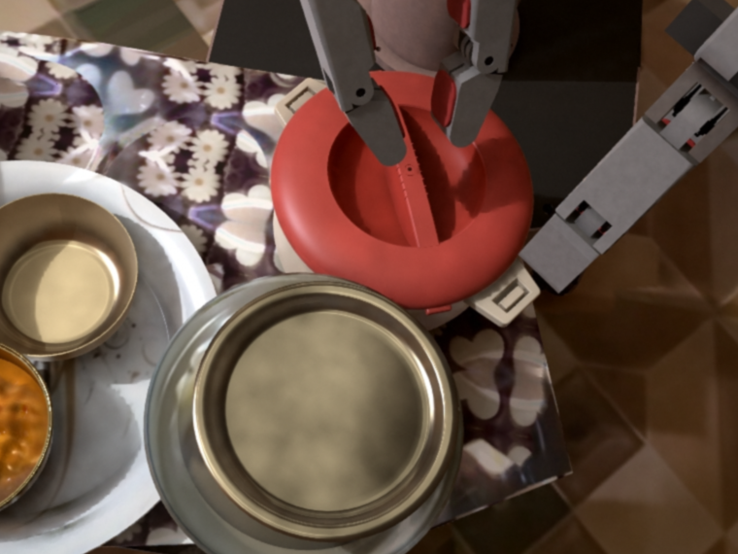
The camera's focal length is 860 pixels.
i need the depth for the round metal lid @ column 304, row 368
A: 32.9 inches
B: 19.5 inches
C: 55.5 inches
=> B: 19.5 inches
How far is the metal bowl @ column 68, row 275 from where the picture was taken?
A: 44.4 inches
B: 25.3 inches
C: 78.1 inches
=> B: 25.3 inches
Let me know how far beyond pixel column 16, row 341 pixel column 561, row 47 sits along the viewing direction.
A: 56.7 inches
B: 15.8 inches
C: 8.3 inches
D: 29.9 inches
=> B: 15.8 inches
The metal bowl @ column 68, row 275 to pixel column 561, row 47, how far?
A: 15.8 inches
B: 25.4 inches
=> B: 25.4 inches
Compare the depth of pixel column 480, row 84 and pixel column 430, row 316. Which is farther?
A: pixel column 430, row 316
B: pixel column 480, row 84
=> A: pixel column 430, row 316
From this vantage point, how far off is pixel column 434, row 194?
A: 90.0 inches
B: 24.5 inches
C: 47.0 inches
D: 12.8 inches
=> B: 24.5 inches
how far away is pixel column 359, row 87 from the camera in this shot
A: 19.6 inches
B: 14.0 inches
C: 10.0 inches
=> A: 19.6 inches
